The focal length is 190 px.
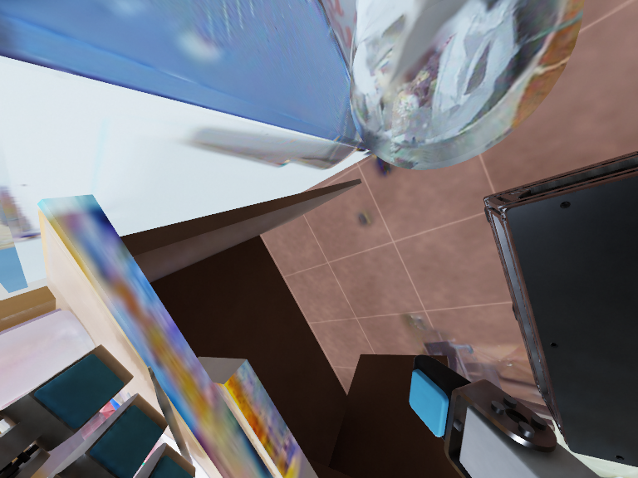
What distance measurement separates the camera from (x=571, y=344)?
1.030ft

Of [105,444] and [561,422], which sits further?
[561,422]

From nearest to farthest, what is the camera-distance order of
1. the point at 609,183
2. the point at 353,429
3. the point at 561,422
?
the point at 609,183 → the point at 561,422 → the point at 353,429

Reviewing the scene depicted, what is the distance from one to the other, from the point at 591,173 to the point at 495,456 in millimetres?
481

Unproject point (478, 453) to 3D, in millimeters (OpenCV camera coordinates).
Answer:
(62, 84, 74)

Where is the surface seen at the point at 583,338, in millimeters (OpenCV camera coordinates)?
(428, 160, 304)

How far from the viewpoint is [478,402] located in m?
0.076

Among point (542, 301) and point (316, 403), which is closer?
point (542, 301)

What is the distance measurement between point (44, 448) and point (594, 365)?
0.623 meters

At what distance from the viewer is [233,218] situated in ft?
0.766

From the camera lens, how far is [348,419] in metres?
0.764

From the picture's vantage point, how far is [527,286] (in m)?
0.315

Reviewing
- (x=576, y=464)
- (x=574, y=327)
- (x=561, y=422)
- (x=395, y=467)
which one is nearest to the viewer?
(x=576, y=464)

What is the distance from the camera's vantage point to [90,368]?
87mm

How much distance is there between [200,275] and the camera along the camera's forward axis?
53.5 cm

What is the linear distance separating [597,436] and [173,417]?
683mm

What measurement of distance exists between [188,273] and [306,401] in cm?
59.5

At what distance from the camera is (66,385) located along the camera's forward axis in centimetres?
8.0

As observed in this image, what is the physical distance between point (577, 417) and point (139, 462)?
0.654 m

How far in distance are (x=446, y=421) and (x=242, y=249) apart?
26.41 inches

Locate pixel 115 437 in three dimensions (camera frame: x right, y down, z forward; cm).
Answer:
(-9.3, 9.1, 8.6)

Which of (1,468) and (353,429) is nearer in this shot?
(1,468)

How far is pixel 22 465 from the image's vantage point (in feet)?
0.230
